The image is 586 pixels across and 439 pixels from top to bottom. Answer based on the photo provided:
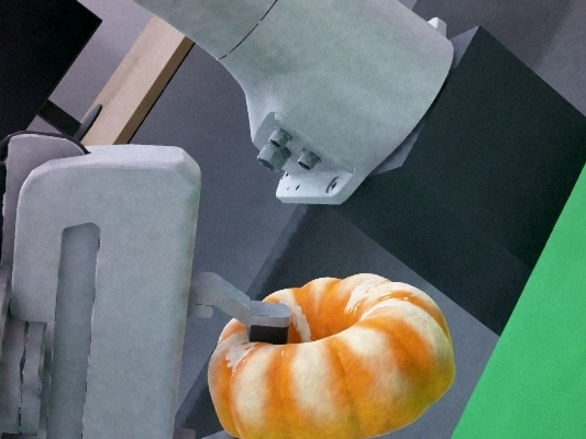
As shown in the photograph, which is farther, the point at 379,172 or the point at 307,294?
the point at 379,172

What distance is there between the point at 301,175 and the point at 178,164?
0.542 m

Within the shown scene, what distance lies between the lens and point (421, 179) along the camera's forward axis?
89.4 centimetres

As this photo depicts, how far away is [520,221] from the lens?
92.9 centimetres

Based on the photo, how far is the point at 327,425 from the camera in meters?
0.492

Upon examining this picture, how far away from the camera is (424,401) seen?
19.78 inches

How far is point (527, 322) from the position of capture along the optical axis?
31.28 inches

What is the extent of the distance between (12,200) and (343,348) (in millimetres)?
152

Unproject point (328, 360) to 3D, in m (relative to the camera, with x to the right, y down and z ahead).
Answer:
(0.015, 0.058, 0.494)

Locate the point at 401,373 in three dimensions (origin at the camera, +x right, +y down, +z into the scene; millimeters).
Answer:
(45, 64, 494)

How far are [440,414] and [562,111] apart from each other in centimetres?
144.9

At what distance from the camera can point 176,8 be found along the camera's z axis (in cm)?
88.7

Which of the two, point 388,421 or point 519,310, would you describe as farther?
point 519,310

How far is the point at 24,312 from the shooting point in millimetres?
501

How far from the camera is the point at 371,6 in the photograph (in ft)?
3.025

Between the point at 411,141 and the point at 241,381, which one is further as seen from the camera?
the point at 411,141

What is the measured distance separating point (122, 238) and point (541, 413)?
0.330 metres

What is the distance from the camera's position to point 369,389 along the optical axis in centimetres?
49.0

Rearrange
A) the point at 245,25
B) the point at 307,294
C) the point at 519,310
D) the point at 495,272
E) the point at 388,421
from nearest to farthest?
the point at 388,421
the point at 307,294
the point at 519,310
the point at 245,25
the point at 495,272

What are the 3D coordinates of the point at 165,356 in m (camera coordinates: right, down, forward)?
(-0.055, 0.059, 0.513)

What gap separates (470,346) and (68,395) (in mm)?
1946

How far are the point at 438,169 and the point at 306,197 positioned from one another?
0.444 feet

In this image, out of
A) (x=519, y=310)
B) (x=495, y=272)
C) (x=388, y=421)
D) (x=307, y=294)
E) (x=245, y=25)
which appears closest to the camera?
(x=388, y=421)
